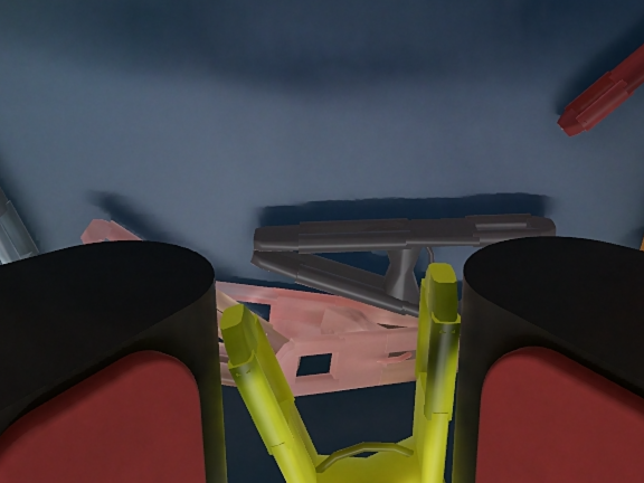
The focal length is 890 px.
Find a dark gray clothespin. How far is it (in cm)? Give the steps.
Position in the image: (266, 255)
Opposite edges: (402, 218), (405, 315)
Apparent span = √((405 − 402)² + (315 − 218)²) = 97 px
Physical span ≈ 2.4 cm
Depth = focal length × physical span ÷ apparent span = 890 × 2.4 ÷ 97 = 22.0 cm
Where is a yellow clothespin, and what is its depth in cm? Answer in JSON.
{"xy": [264, 401], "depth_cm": 11.5}
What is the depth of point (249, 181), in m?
0.217
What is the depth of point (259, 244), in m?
0.208
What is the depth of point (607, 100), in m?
0.194
